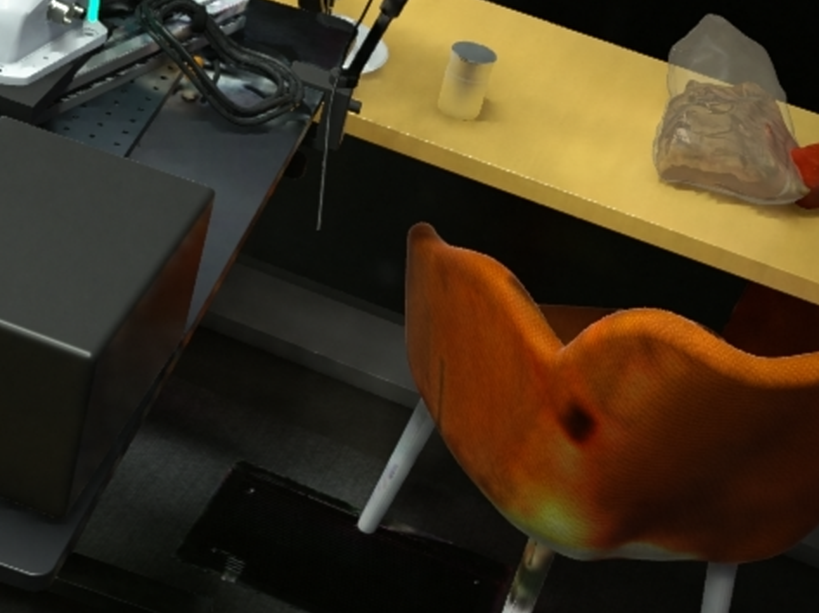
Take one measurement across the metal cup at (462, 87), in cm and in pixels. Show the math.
True size ≈ 9.7 cm
Edge pixels: (453, 117), (477, 43)
Apparent size = sqrt((477 - 453)^2 + (117 - 43)^2) = 78 px
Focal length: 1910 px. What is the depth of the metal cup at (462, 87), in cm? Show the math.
Depth = focal length * true size / apparent size = 1910 * 9.7 / 78 = 237.5 cm
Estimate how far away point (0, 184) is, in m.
1.46
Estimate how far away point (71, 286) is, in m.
1.37
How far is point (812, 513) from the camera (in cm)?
227.3
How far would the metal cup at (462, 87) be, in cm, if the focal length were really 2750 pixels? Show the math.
Depth = focal length * true size / apparent size = 2750 * 9.7 / 78 = 342.0 cm
